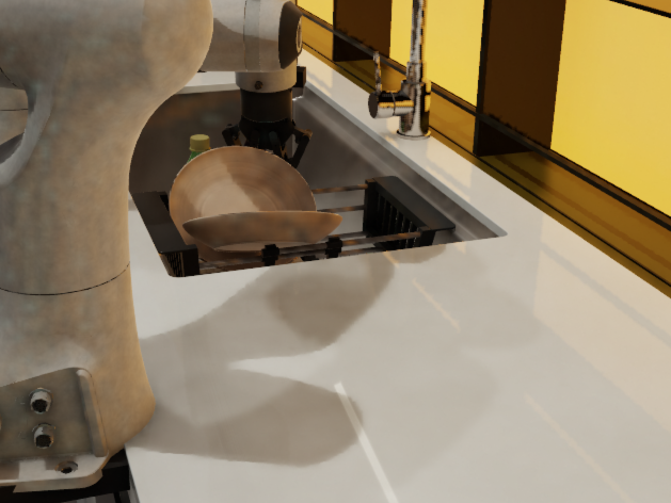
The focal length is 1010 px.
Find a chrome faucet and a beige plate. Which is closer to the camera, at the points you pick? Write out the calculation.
Chrome faucet: pixel (417, 102), depth ≈ 148.9 cm
Beige plate: pixel (268, 227), depth ≈ 116.9 cm
Depths: 116.9 < 148.9
Answer: beige plate
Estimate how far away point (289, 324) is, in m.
0.962
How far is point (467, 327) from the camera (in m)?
0.960
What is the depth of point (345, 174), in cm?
164.3
